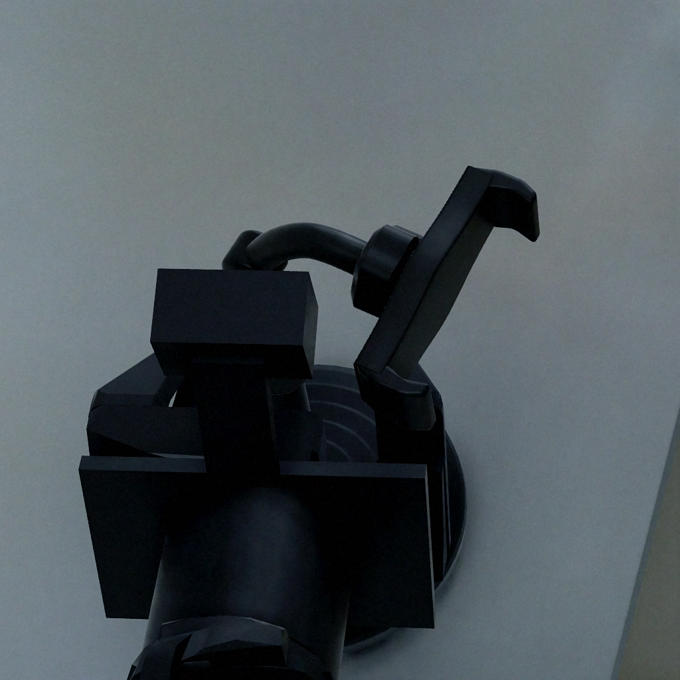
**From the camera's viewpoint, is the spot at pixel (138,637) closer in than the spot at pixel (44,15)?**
yes

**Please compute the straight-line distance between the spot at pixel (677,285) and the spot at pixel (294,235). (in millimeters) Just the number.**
262

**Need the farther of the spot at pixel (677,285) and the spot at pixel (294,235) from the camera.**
spot at pixel (677,285)

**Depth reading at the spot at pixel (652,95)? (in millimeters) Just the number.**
1031

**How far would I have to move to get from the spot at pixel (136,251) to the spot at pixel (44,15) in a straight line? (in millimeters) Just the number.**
124

